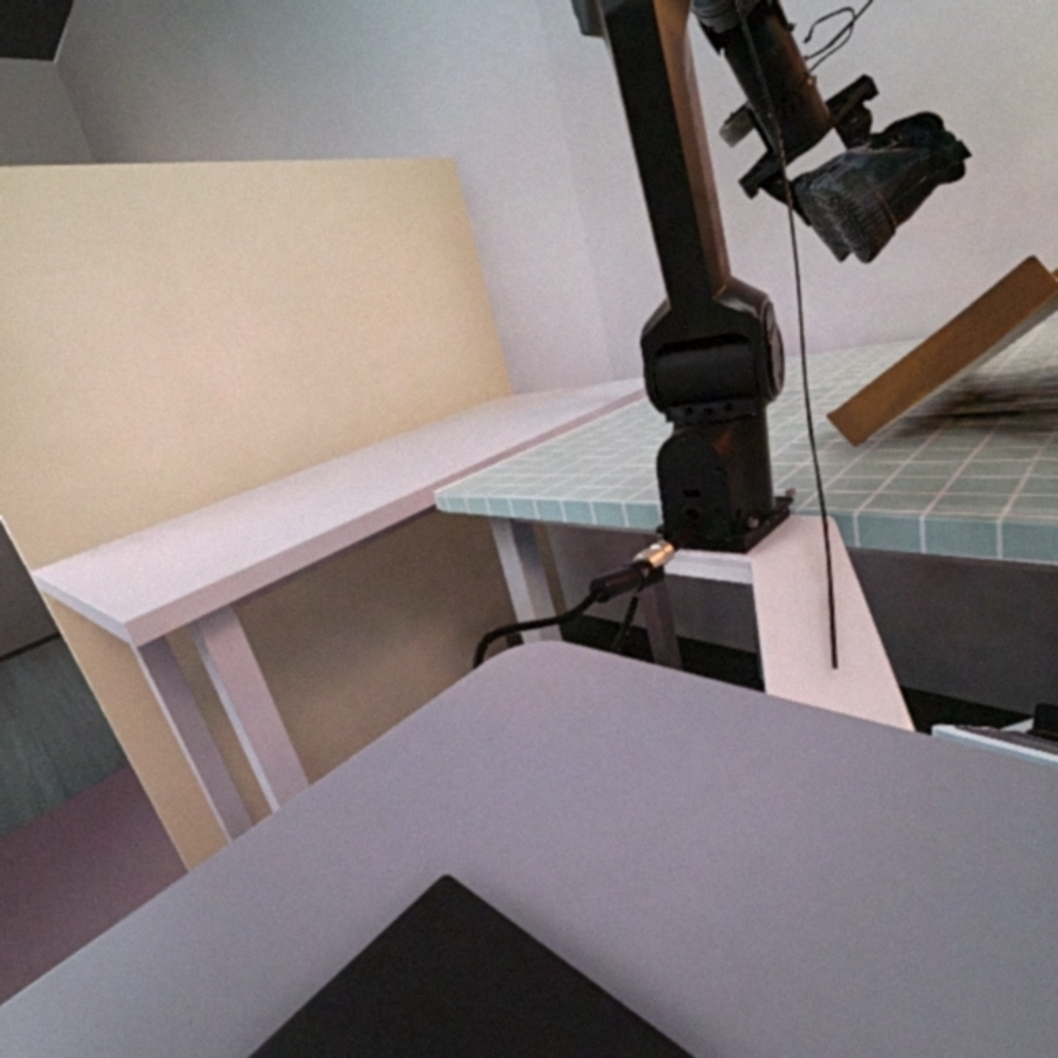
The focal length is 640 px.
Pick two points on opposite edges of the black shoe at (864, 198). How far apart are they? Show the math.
Physical span ≈ 16.9 cm
Opposite edges: (815, 231), (956, 138)
Span in the image = sqrt((956 - 815)^2 + (231 - 138)^2) = 169 px
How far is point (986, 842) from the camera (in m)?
0.16
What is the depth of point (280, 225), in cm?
142.5
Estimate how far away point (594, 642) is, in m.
1.94
